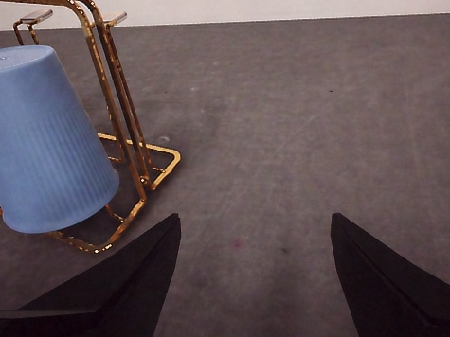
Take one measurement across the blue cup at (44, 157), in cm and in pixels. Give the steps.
True span: about 12.3 cm
Edges: (3, 48), (71, 225)
Span in pixels = sqrt((71 - 3)^2 + (225 - 48)^2) = 190 px
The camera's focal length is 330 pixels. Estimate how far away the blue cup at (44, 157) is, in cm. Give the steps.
Distance from the camera = focal length * true span / span in pixels = 330 * 12.3 / 190 = 21.4 cm
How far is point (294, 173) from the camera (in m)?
0.316
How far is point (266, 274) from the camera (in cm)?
23.7
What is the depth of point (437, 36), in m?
0.544
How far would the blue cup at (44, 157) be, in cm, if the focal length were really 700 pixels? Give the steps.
Distance from the camera = focal length * true span / span in pixels = 700 * 12.3 / 190 = 45.3 cm
